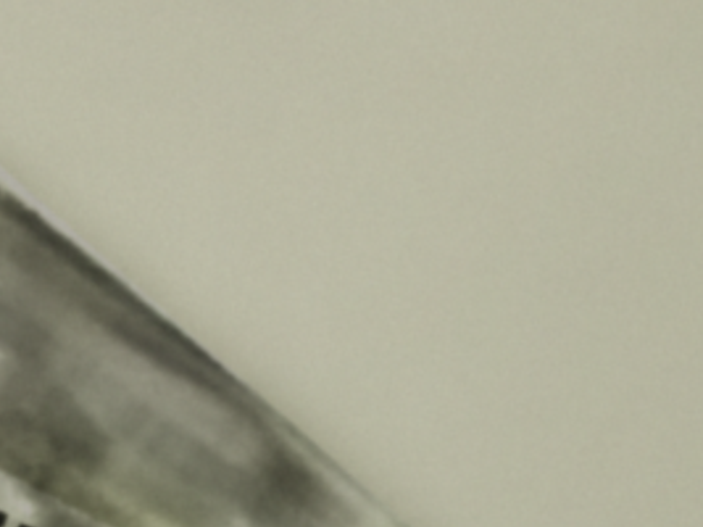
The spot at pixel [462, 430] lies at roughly 104.8 cm from the camera.
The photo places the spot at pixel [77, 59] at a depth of 105.7 cm.
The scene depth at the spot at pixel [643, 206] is 105.5 cm.
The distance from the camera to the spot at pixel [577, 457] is 104.7 cm.
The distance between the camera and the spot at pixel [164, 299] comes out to 105.0 cm.
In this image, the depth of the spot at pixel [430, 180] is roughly 105.5 cm.
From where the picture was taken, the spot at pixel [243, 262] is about 105.2 cm away.
